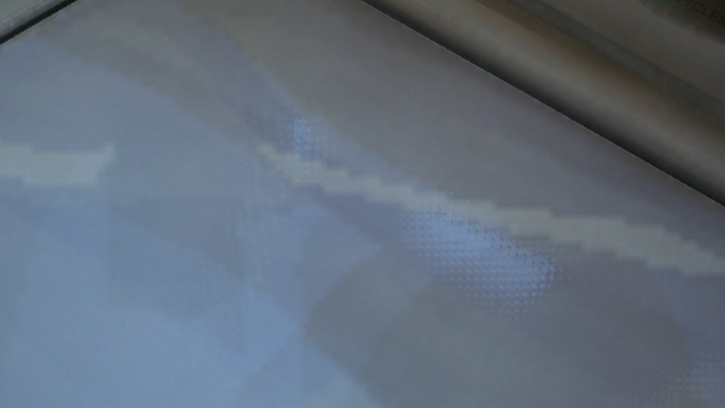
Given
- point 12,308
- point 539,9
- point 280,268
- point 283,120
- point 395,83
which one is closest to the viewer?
point 12,308

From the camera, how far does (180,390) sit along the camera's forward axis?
239mm

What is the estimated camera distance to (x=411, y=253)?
28.7 centimetres

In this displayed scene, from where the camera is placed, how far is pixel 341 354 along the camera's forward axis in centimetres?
25.8

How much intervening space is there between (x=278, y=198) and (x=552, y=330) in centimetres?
9.1

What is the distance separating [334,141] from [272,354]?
3.31 inches

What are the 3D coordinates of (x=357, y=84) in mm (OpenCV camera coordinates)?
(-2, -41, 329)

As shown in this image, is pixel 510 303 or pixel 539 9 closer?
pixel 510 303

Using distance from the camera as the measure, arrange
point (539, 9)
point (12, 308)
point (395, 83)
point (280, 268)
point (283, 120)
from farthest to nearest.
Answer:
point (539, 9), point (395, 83), point (283, 120), point (280, 268), point (12, 308)

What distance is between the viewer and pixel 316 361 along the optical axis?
0.25m

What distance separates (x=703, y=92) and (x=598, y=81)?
3.7 cm

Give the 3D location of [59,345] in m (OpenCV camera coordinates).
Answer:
(-0.077, 0.036, 0.239)

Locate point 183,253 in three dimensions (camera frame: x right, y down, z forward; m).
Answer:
(-0.050, 0.014, 0.267)

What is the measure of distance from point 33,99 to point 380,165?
109 millimetres

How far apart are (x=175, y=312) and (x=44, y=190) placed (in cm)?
5.4

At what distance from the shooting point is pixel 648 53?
33.9cm

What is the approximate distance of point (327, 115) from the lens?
31.6 centimetres

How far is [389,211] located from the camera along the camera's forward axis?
29.5 cm

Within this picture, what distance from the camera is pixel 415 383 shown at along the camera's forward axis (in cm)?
25.7

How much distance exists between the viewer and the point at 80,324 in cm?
24.4

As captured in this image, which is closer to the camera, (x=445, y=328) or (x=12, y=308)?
(x=12, y=308)
